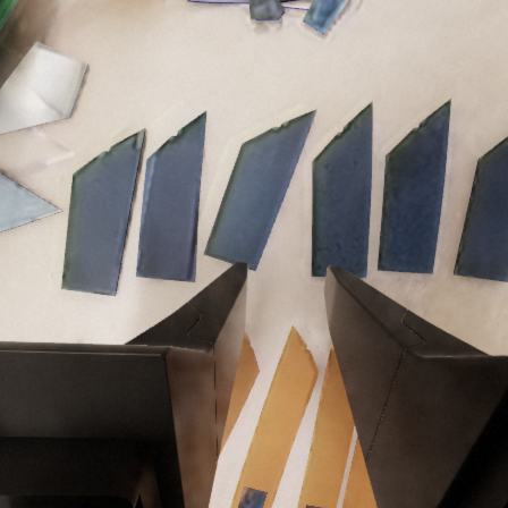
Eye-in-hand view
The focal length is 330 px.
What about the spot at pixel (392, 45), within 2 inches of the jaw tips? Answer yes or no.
no
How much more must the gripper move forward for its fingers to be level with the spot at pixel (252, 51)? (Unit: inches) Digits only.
2.2
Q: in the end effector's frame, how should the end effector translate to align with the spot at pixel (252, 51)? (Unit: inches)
left: 0.4; up: 2.7
